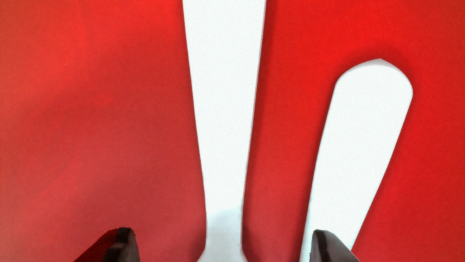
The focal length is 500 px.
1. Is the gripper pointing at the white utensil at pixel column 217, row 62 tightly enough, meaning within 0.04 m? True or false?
True
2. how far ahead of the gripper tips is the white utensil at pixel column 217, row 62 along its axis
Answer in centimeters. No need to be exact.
5 cm
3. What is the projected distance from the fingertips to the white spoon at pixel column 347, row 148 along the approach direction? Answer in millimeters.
50 mm
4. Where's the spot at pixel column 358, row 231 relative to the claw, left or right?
Right
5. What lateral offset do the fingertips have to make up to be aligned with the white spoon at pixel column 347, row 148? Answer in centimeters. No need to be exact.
4 cm right
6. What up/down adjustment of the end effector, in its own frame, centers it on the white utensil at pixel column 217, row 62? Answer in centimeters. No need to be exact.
2 cm up
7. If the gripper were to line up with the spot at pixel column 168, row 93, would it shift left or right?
Left
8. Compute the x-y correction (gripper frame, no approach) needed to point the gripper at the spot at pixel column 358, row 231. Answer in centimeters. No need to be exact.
4 cm right / 4 cm down
